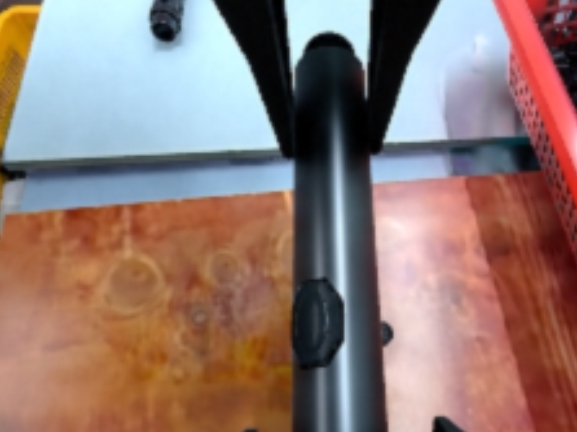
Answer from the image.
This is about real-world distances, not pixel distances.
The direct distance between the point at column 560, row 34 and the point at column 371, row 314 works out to 32.3 cm.
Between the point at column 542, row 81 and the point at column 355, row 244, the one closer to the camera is the point at column 355, row 244.
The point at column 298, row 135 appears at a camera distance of 14.2 cm.
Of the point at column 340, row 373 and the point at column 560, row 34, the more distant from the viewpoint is the point at column 560, row 34.
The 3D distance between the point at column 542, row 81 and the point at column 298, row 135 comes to 16.2 cm.
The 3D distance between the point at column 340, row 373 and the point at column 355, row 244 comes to 3.6 cm.
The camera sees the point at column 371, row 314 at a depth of 10.9 cm.
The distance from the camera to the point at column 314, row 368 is 10.1 cm.
